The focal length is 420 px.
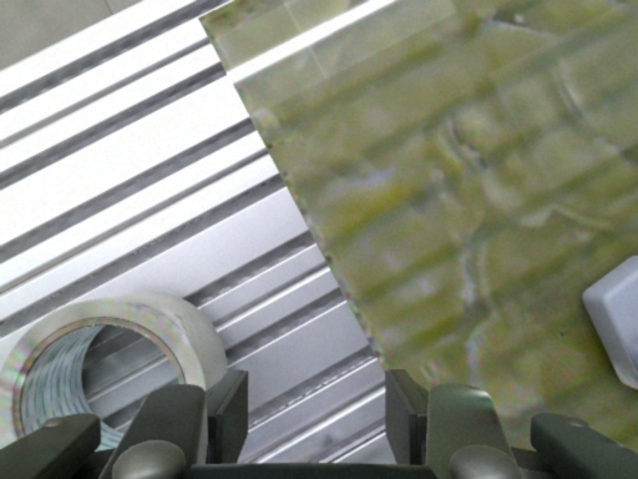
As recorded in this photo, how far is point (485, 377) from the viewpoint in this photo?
26.2 centimetres

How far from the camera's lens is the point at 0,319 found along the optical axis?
25.2cm

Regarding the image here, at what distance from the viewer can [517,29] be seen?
274 millimetres

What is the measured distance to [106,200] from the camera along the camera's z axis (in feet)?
0.885

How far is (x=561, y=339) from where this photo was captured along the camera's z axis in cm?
26.5

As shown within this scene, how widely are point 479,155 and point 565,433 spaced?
8.66 inches

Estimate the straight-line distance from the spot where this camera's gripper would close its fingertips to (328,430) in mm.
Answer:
140

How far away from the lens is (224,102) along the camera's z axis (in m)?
0.264

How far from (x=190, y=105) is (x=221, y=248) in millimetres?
92

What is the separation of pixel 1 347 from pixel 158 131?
0.160 meters

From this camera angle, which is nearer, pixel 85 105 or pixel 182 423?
pixel 182 423

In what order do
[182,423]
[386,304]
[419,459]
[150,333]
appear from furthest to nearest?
[386,304] → [150,333] → [419,459] → [182,423]

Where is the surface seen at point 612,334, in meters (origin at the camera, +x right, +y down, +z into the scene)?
(0.175, 0.057, 0.250)

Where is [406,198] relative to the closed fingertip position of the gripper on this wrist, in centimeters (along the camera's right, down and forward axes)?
(5.6, -7.6, 13.1)

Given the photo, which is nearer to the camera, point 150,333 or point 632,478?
point 632,478

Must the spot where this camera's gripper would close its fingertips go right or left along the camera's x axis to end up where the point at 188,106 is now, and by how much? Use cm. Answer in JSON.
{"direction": "left", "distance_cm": 8.1}

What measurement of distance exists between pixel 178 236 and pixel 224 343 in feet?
0.246

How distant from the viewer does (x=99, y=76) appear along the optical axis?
262 millimetres

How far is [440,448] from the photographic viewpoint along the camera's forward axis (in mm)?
45

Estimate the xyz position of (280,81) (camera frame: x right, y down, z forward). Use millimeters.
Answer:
(-24, -100, 265)

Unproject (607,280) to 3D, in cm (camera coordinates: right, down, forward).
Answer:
(17.8, 2.5, 25.8)

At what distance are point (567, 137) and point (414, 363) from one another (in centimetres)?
17.6

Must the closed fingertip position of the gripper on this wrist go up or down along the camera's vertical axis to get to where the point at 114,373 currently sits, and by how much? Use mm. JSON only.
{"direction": "down", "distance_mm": 30}

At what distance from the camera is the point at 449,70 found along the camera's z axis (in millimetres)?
270

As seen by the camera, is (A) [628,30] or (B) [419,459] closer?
(B) [419,459]

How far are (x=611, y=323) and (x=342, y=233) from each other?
167 mm

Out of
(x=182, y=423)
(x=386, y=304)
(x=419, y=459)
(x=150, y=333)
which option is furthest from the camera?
(x=386, y=304)
